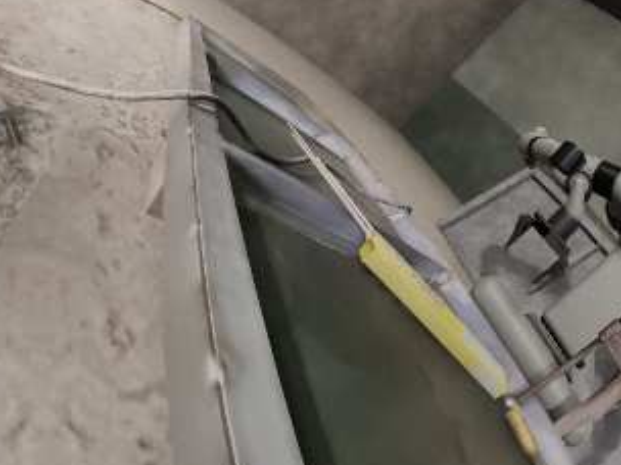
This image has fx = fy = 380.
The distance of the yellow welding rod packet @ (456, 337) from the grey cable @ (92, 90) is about 620 millimeters.
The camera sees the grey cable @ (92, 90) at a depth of 400 millimeters.
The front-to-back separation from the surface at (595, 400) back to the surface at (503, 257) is 1145 millimeters.
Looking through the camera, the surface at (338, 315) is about 427 millimeters away.
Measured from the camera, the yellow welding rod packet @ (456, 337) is 551 millimeters away.
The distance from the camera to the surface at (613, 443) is 902 millimeters.
